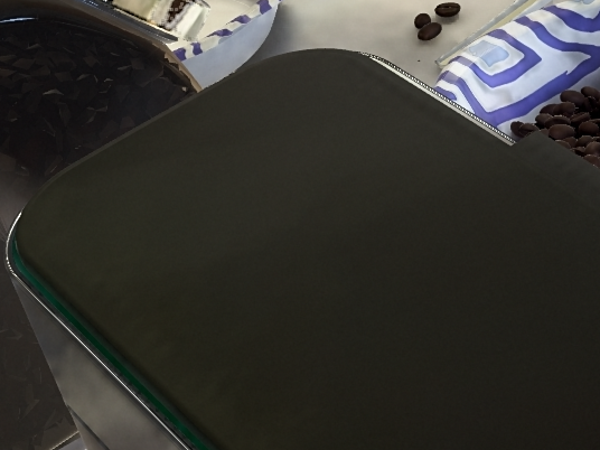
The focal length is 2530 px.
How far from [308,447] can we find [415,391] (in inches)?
1.10

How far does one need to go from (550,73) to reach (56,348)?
41.9cm

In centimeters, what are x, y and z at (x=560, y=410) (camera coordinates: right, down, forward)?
(5.8, 4.1, 55.9)

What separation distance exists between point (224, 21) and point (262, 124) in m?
0.50

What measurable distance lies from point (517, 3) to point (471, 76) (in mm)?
105

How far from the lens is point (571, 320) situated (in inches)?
22.96

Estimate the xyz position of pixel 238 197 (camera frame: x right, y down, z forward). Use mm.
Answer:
(-16, -7, 662)

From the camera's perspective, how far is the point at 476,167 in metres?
0.64

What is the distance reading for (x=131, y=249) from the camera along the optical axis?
2.156ft

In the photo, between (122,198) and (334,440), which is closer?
(334,440)

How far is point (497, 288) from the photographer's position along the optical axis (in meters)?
0.60

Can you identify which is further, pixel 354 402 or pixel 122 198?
pixel 122 198

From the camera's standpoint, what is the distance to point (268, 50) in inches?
45.39

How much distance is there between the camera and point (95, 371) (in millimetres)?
635

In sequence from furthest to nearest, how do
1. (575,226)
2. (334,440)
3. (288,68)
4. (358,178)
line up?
(288,68) > (358,178) > (575,226) > (334,440)

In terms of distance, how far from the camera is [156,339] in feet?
2.04

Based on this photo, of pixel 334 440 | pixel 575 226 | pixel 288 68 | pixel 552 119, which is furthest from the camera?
pixel 552 119

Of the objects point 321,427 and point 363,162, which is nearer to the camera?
point 321,427

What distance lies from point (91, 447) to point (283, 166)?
98 millimetres

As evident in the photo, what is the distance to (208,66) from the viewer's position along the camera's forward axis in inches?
44.21

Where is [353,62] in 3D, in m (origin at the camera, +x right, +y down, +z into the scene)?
(0.015, -0.045, 0.700)

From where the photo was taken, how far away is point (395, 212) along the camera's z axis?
637 millimetres

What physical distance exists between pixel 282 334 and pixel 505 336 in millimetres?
57
